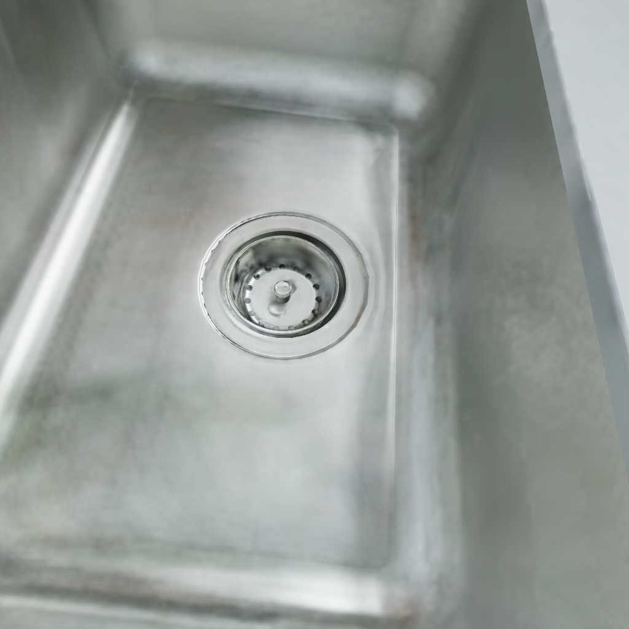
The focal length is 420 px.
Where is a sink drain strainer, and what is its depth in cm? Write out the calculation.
Location: (306, 277)
Edge pixels: (232, 260), (331, 309)
Span in the image = sqrt((331 - 232)^2 + (309 - 260)^2) = 110 px
Physical span ≈ 7.9 cm
Distance = focal length * physical span / span in the image = 420 * 7.9 / 110 = 30.2 cm
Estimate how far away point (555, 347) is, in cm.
15.1
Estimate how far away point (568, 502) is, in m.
0.13
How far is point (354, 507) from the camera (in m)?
0.23
